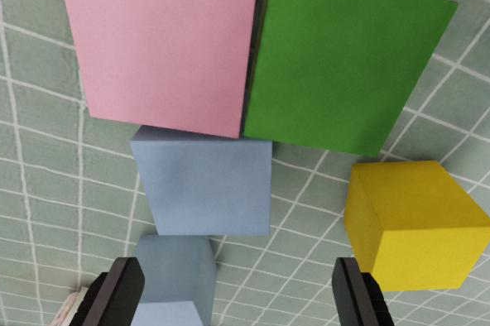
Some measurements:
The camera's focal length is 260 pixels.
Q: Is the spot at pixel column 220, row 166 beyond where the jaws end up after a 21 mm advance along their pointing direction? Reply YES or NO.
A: YES
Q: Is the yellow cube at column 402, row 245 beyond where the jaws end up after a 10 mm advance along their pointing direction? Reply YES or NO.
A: YES
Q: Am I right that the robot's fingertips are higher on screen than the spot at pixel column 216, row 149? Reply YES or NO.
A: NO
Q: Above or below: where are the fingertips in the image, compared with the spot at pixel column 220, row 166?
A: below
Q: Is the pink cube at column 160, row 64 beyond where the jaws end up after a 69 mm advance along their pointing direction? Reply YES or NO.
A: NO
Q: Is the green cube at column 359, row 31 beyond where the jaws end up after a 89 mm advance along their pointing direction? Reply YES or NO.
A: NO
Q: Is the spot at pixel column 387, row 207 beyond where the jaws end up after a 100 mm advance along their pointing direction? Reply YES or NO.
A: NO
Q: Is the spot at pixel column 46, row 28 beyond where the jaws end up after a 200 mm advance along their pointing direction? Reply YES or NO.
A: NO
